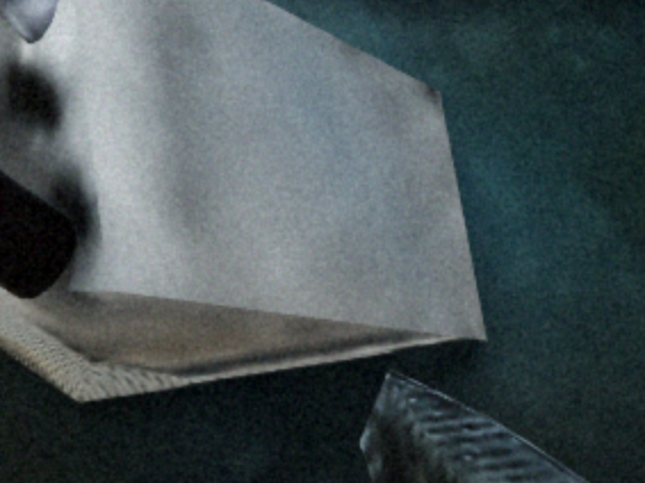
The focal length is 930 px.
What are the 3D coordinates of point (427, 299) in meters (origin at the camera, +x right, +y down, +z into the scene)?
(0.025, 0.014, 0.242)

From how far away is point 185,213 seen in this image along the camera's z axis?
0.16 meters

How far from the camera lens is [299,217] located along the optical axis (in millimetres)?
197

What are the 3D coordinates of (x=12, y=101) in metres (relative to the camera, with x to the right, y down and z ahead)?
(-0.057, -0.026, 0.166)

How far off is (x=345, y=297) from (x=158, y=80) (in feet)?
0.22

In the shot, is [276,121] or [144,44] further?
[276,121]

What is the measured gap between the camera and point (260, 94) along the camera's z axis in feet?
0.65

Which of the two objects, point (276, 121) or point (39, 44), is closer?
point (39, 44)

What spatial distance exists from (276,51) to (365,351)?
0.09m

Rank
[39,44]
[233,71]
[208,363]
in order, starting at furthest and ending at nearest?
[208,363], [233,71], [39,44]

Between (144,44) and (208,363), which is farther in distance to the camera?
(208,363)

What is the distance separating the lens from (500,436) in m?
0.10

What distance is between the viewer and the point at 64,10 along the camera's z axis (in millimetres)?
155

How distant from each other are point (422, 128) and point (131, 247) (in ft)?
0.46

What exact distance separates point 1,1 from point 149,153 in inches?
1.44

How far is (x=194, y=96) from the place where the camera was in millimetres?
176

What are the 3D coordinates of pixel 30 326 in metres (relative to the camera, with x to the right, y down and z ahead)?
(-0.060, 0.018, 0.184)

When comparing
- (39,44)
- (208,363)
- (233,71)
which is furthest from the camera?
(208,363)

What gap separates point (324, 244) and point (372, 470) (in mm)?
99

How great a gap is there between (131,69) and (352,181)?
0.247ft

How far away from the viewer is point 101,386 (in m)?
0.23

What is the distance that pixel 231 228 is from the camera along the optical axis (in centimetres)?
17.4

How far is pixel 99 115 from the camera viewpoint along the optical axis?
0.15 m
